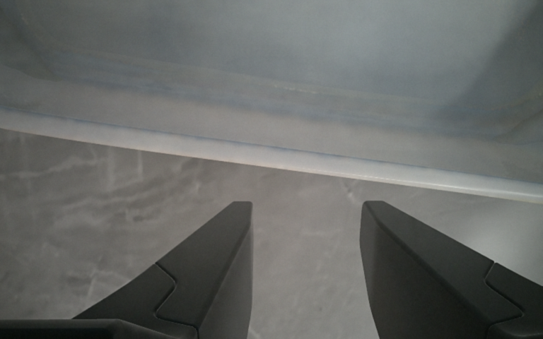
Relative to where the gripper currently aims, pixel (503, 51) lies 8.3 centimetres right and 1.4 centimetres up.
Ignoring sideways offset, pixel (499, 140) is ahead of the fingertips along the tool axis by 9.3 centimetres.
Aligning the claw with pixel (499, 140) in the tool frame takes 7.9 centimetres right and 1.5 centimetres down.
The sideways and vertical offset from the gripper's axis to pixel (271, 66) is 0.6 centimetres left and 0.9 centimetres up.
